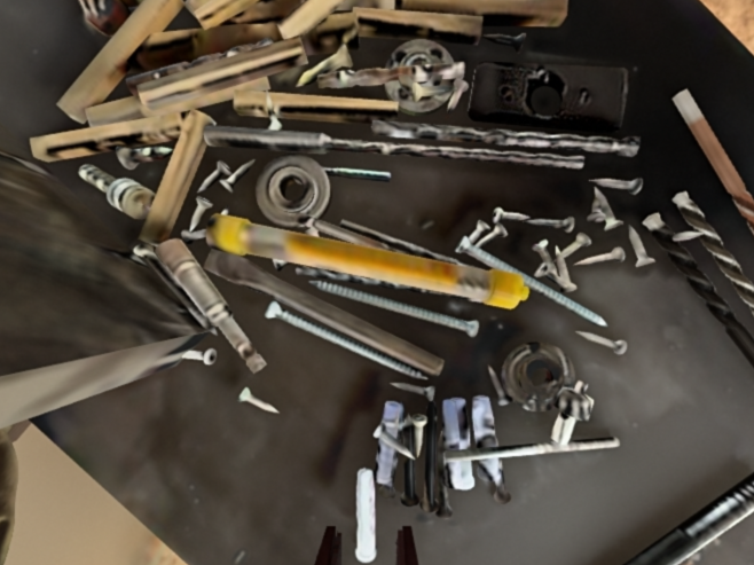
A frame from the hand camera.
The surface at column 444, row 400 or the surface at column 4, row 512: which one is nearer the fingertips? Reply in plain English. Comparing the surface at column 444, row 400 with the surface at column 4, row 512, the fingertips are nearer to the surface at column 444, row 400.
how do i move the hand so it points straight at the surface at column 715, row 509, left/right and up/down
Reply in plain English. In the wrist camera view, aligning the jaws with the surface at column 715, row 509 takes a move of 15.4 cm to the right and 1.4 cm up.
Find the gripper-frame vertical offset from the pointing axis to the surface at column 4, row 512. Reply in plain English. The up/down move of the end effector in its own frame that lines it up with the surface at column 4, row 512 is 6.8 cm down.
